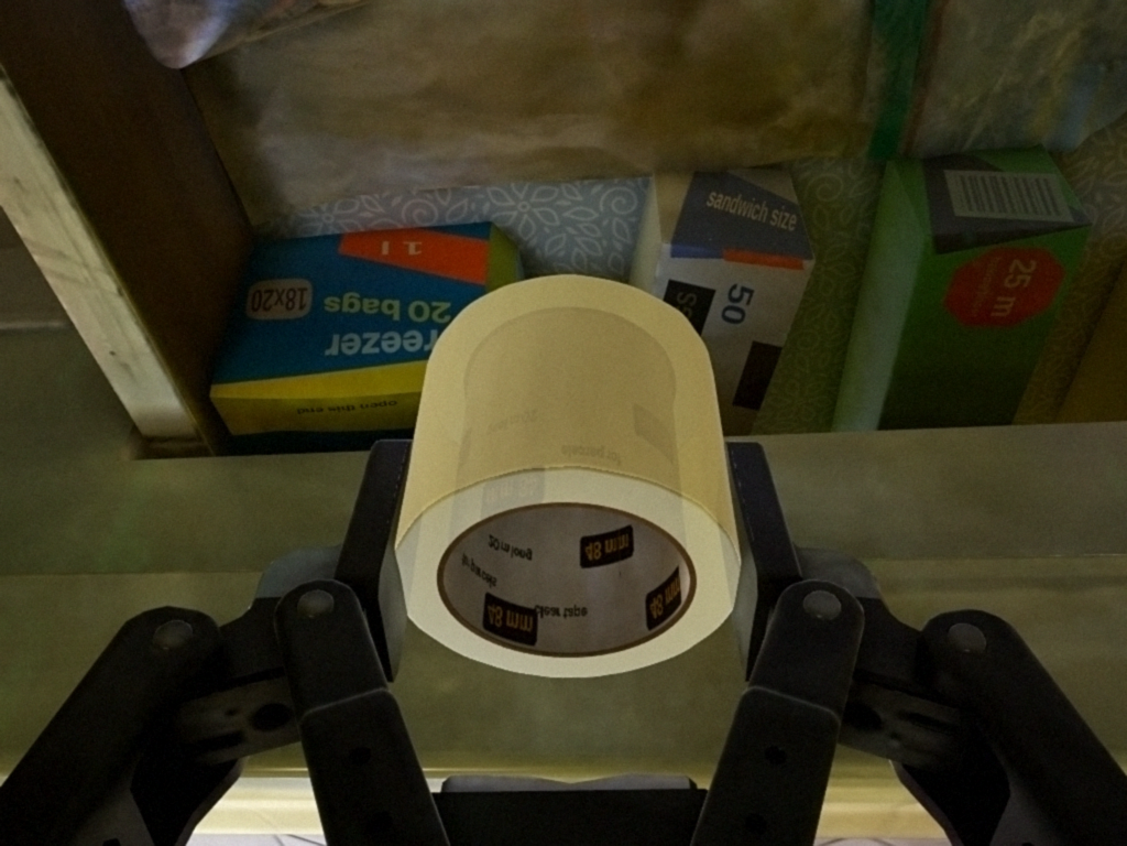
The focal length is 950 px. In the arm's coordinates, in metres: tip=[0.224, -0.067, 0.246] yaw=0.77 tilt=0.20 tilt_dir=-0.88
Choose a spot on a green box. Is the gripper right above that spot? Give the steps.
Green box: at (973, 218)
Spot straight below the gripper: (575, 59)
Gap right in the picture ≈ 0.124 m
Gap up in the picture ≈ -0.031 m
Picture right, in the arm's axes = (cos(yaw), sin(yaw)) = (cos(0.77), sin(0.77)) = (0.718, 0.696)
Picture up, in the arm's axes = (-sin(yaw), cos(yaw)) = (-0.696, 0.718)
Move = gap right * picture right + gap up * picture up = 0.124 * (0.718, 0.696) + (-0.031) * (-0.696, 0.718) = (0.111, 0.064) m
Target = tip + move = (0.224, -0.067) + (0.111, 0.064) = (0.335, -0.003) m
Length of the move = sqrt(0.111^2 + 0.064^2) = 0.128 m
Lined up (within 0.02 m)? 0.128 >= 0.02, so no
